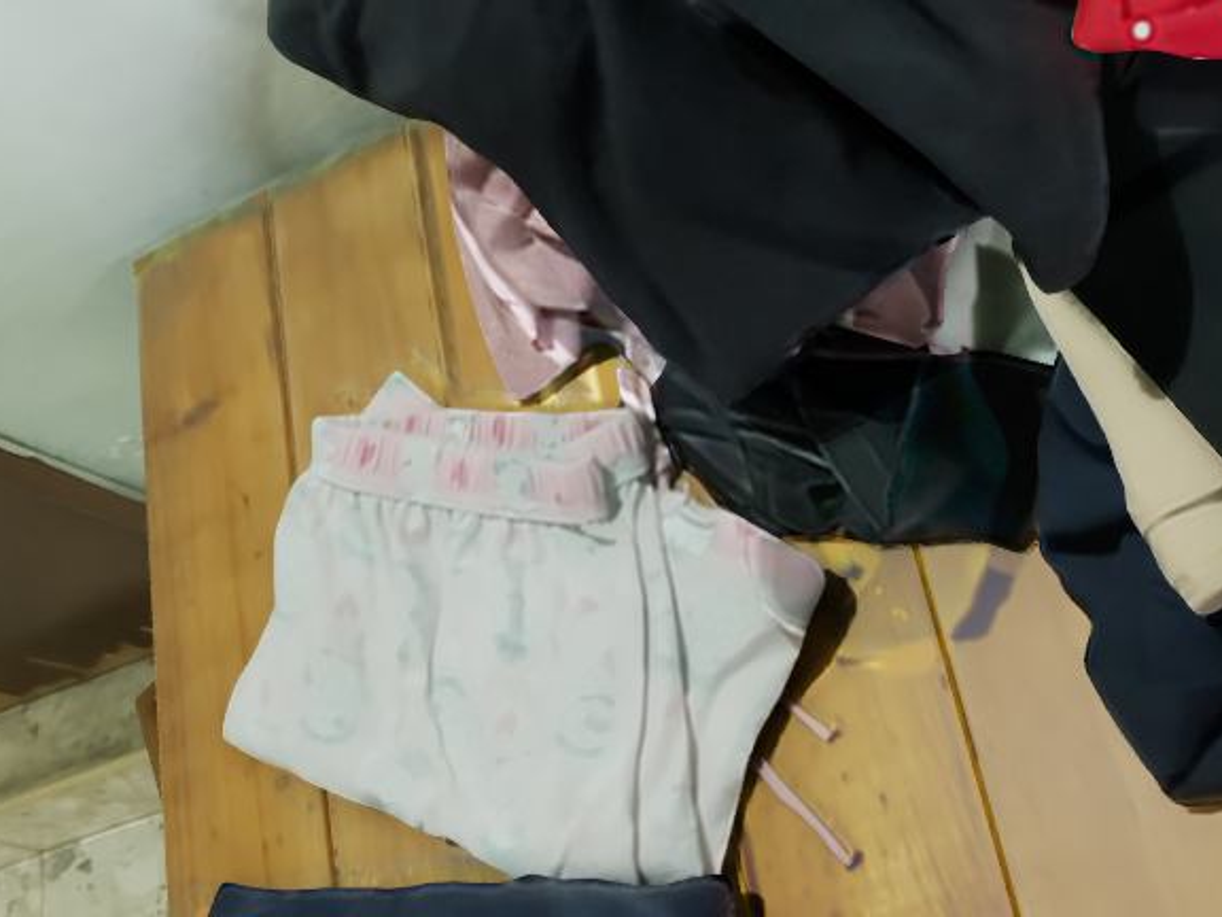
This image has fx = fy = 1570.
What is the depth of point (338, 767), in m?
0.690
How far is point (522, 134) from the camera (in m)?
0.567
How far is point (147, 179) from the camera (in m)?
0.833
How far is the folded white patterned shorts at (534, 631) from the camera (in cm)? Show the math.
Actual size ≈ 19.4 cm
Opposite edges: (530, 411), (539, 874)
Apparent size = √((539 - 530)² + (874 - 411)²) = 463 px
Depth = focal length × actual size / apparent size = 1570 × 19.4 / 463 = 65.8 cm
